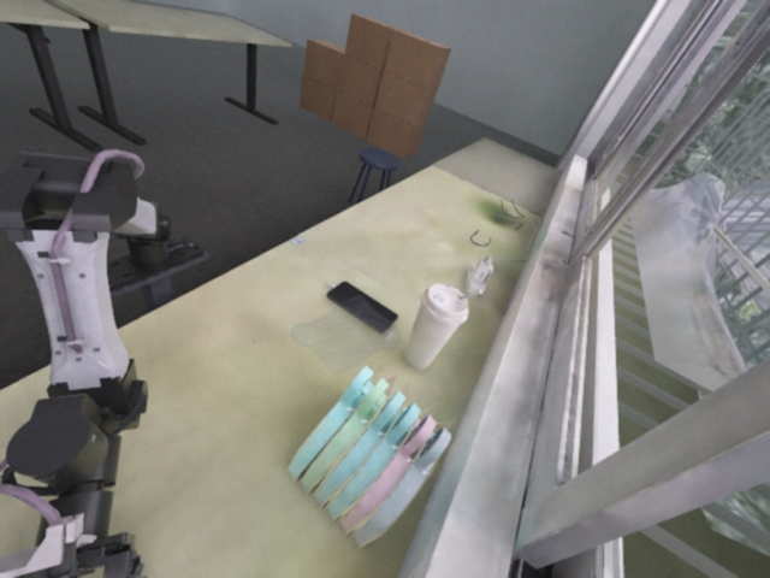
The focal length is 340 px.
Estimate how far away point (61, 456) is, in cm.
30.3
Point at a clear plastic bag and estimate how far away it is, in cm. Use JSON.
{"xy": [361, 325], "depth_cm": 75.0}
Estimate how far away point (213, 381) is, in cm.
58.1
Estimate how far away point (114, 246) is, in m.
1.751
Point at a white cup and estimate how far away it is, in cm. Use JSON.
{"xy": [427, 334], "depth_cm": 63.4}
